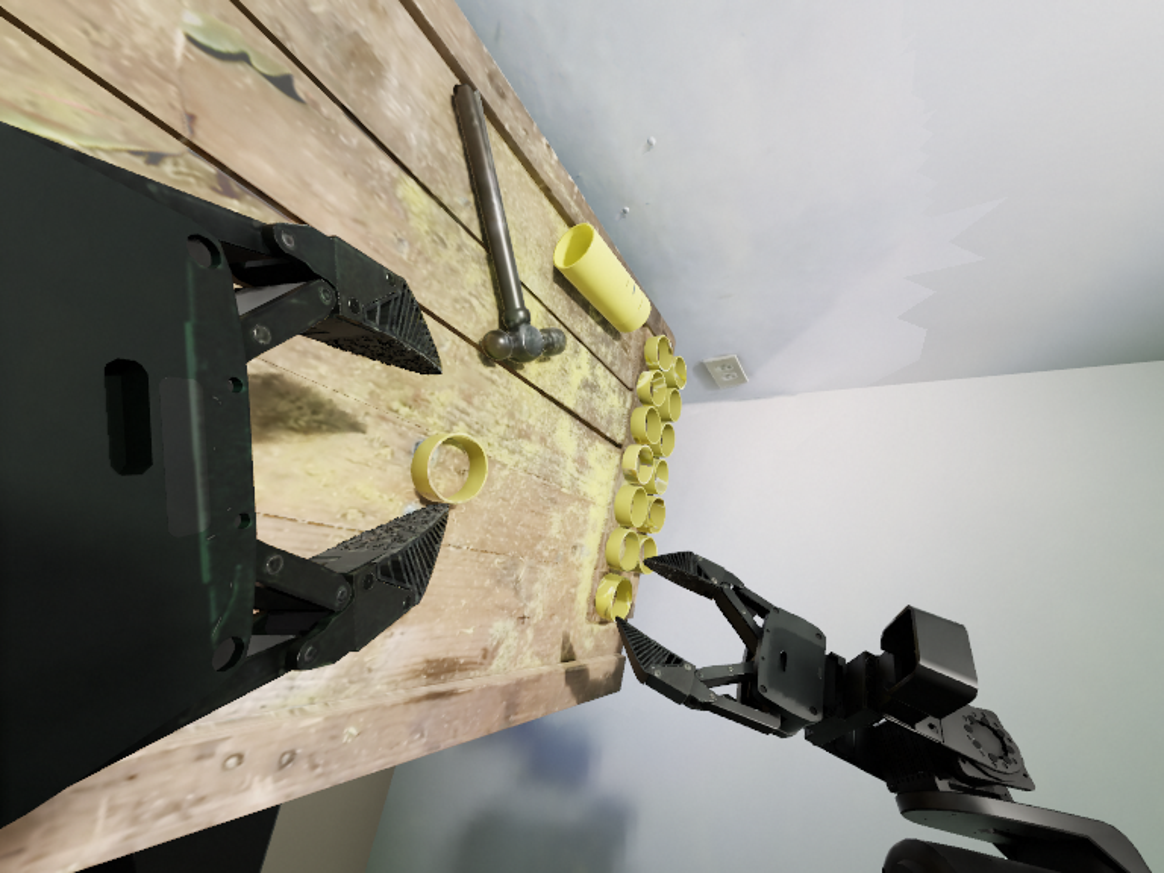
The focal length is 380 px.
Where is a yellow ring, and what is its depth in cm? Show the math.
Position in the image: (419, 461)
Endpoints: (411, 469), (487, 469)
Span in the image = 487 - 411 = 76 px
True span ~ 5.5 cm
Distance from the camera = focal length * true span / span in the image = 380 * 5.5 / 76 = 27.5 cm
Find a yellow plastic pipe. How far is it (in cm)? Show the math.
Position in the image: (573, 249)
Endpoints: (562, 235), (636, 312)
Span in the image = sqrt((636 - 562)**2 + (312 - 235)**2) = 107 px
True span ~ 11.4 cm
Distance from the camera = focal length * true span / span in the image = 380 * 11.4 / 107 = 40.5 cm
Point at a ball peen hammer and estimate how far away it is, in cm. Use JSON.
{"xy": [519, 319], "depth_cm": 31.7}
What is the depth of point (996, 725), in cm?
25.4
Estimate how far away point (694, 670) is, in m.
0.304
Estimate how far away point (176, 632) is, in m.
0.057
